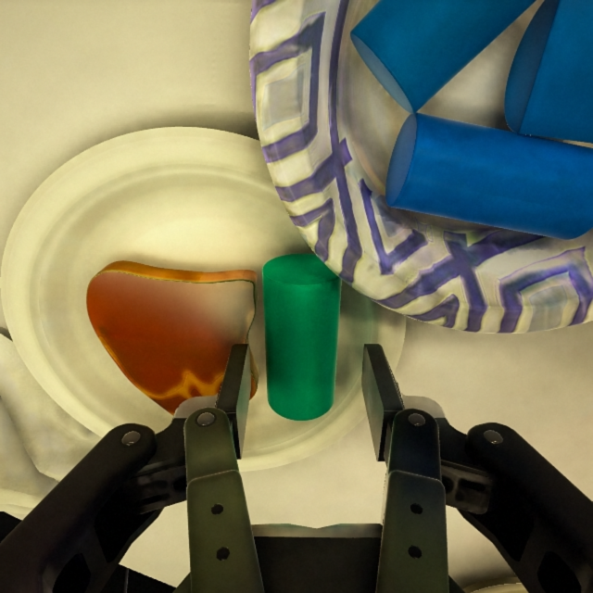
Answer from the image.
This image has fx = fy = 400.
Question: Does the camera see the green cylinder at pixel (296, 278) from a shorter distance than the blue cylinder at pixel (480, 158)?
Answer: No.

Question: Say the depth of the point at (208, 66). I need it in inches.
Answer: 5.0 inches, roughly.

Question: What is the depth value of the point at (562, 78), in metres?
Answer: Around 0.110 metres.

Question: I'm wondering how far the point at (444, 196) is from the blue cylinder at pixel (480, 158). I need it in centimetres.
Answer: Roughly 1.3 centimetres.

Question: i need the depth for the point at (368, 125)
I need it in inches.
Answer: About 5.2 inches.

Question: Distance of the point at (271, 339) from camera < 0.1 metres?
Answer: No.

